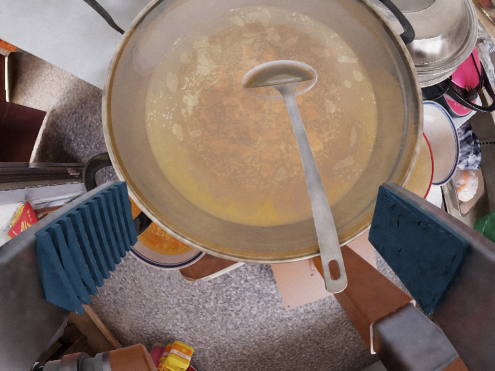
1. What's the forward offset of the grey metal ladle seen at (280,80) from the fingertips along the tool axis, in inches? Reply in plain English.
Along where the gripper points, the separation between its tips and the grey metal ladle seen at (280,80) is 7.4 inches.
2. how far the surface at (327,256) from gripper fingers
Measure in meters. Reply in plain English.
The surface at (327,256) is located 0.145 meters from the end effector's fingertips.
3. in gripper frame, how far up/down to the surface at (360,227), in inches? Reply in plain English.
The TCP, moving up or down in the gripper's frame to center on the surface at (360,227), needs to go 2.6 inches down.
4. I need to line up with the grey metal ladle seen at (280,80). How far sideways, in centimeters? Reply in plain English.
Seen from the wrist camera, the grey metal ladle seen at (280,80) is offset from the fingertips by 3.3 centimeters to the right.
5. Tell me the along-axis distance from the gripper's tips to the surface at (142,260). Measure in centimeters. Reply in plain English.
To be level with the surface at (142,260), the gripper must still advance 23.1 centimeters.
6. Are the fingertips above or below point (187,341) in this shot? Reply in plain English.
In the shot, the fingertips are above point (187,341).
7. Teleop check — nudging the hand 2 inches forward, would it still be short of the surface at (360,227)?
Yes
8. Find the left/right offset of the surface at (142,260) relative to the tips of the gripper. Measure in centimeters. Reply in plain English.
I need to move sideways to line up with the surface at (142,260), and the move is 19.5 centimeters to the left.
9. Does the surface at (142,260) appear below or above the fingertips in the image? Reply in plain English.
In the image, the surface at (142,260) is below the fingertips.
